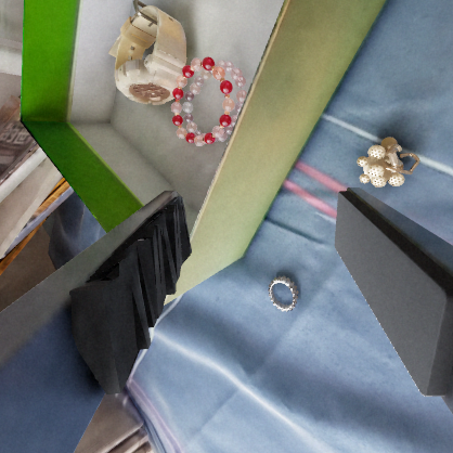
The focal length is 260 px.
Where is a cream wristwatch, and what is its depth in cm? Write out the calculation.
Location: (147, 78)
Endpoints: (132, 99), (164, 12)
Apparent span = sqrt((164 - 132)**2 + (99 - 12)**2) = 93 px
Actual span ~ 6.2 cm
Depth = focal length * actual span / apparent span = 260 * 6.2 / 93 = 17.3 cm
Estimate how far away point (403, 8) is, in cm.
11.9
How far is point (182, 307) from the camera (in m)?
0.249
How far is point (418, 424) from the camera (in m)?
0.137
